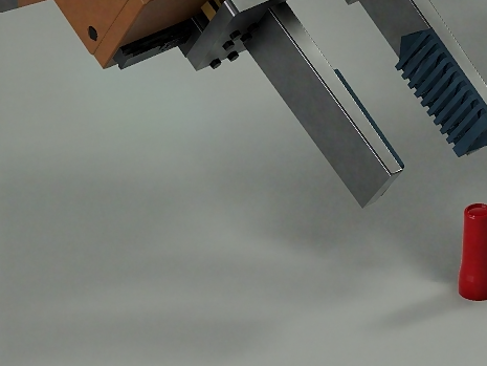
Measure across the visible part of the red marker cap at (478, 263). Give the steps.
Actual span: about 3.4 cm
Opposite edges: (478, 203), (478, 300)
Apparent span = 300 - 203 = 97 px
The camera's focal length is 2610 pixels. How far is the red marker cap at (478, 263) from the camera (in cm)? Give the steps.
Distance = focal length * actual span / apparent span = 2610 * 3.4 / 97 = 91.5 cm
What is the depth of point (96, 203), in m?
0.96
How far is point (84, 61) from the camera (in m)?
1.06
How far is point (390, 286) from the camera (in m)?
0.91
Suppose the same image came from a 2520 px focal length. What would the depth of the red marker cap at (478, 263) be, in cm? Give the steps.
Distance = focal length * actual span / apparent span = 2520 * 3.4 / 97 = 88.3 cm
